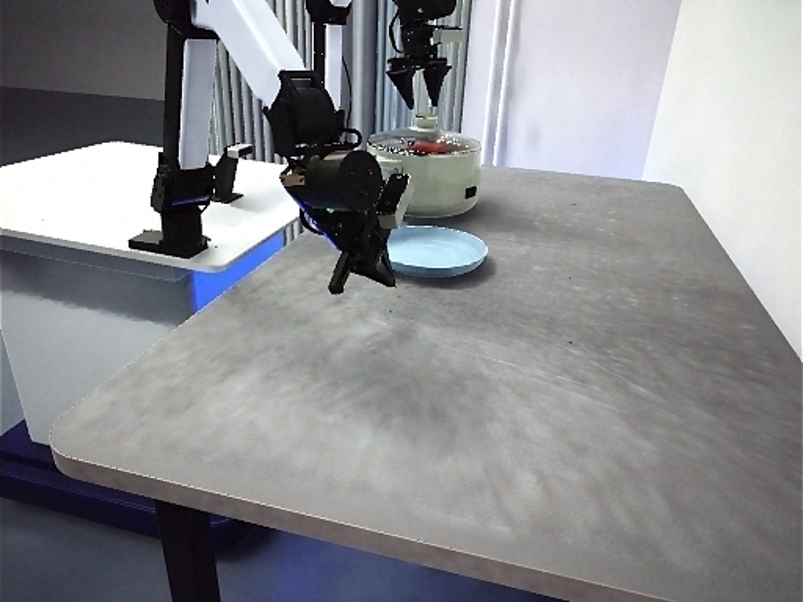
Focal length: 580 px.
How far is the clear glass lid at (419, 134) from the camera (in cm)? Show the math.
Real size ≈ 20.2 cm
Endpoints: (370, 134), (466, 134)
Size in pixels = 466 − 370 = 96 px
Depth = focal length × real size ÷ size in pixels = 580 × 20.2 ÷ 96 = 122.0 cm
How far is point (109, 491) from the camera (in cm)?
131.2
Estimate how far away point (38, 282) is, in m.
1.179
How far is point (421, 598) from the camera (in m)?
1.248
